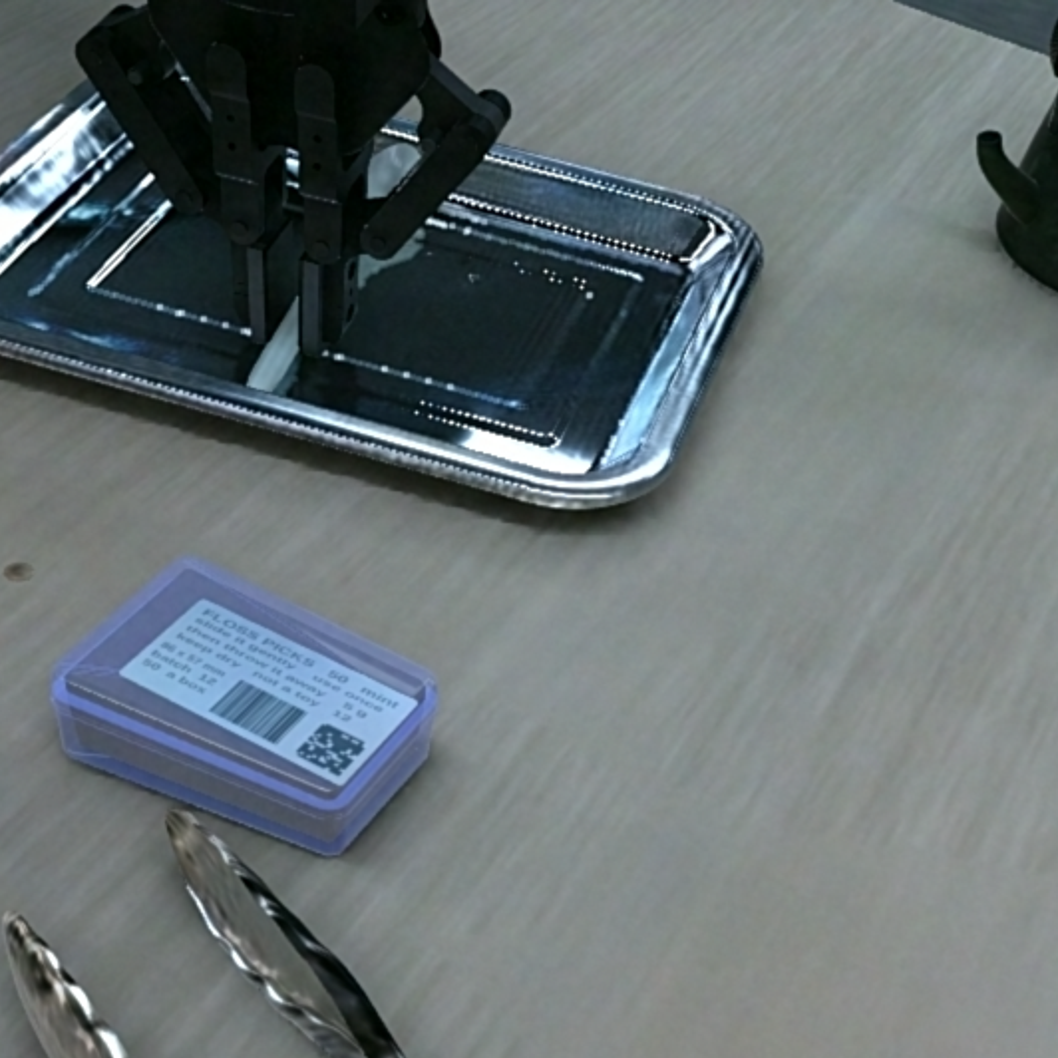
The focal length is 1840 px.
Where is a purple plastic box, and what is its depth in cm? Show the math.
Location: (213, 724)
Edge pixels: (88, 634), (401, 787)
Apparent span = sqrt((401 - 88)^2 + (787 - 634)^2) = 348 px
Actual span ≈ 8.5 cm
Distance from the camera = focal length * actual span / apparent span = 1840 * 8.5 / 348 = 44.9 cm
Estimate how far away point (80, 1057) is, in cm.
37.2
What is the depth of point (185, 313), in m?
0.607
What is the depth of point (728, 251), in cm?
65.8
